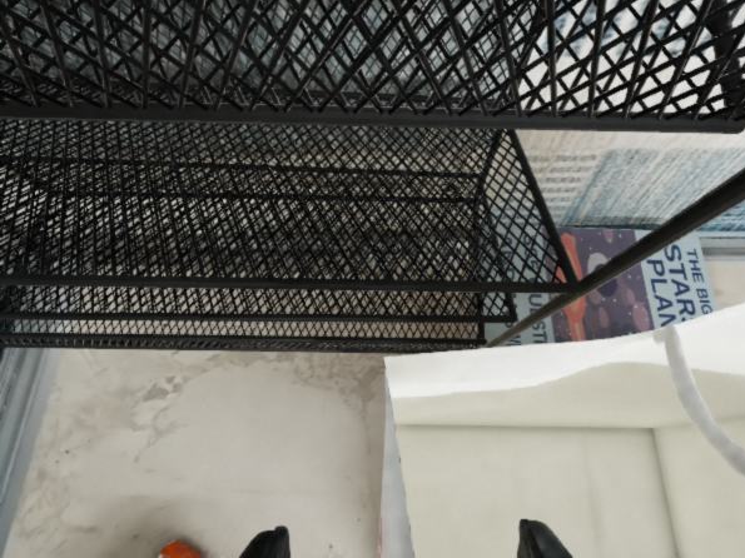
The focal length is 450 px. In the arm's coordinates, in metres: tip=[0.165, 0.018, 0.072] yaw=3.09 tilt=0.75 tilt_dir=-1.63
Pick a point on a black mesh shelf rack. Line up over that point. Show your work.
Black mesh shelf rack: pixel (734, 85)
Spot straight below the gripper: (401, 536)
Offset right in the picture ≈ 0.051 m
Offset up in the picture ≈ 0.071 m
Picture right, in the arm's axes = (cos(yaw), sin(yaw)) = (cos(3.09), sin(3.09)) = (-0.999, 0.052)
Picture up, in the arm's axes = (-sin(yaw), cos(yaw)) = (-0.052, -0.999)
Move = offset right × picture right + offset up × picture up = 0.051 × (-0.999, 0.052) + 0.071 × (-0.052, -0.999) = (-0.055, -0.068) m
Target = tip + move = (0.165, 0.018) + (-0.055, -0.068) = (0.110, -0.050) m
Distance to move = √((-0.055)² + (-0.068)²) = 0.087 m
Lined up already (within 0.02 m)? 0.087 ≥ 0.02, so no
